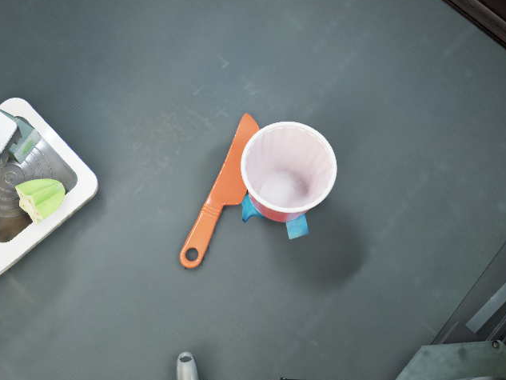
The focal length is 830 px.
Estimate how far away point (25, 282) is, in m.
0.93
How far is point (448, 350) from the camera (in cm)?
88.7
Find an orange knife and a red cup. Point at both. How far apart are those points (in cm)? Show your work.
Orange knife: at (230, 193), depth ≈ 96.9 cm
Red cup: at (282, 187), depth ≈ 97.7 cm
Gap in the image plane ≈ 6.1 cm
Depth gap = 97.7 - 96.9 = 0.8 cm
Distance = √(gap in the image plane² + depth gap²) = √(6.1² + 0.8²) = 6.2 cm
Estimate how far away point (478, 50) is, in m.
1.05
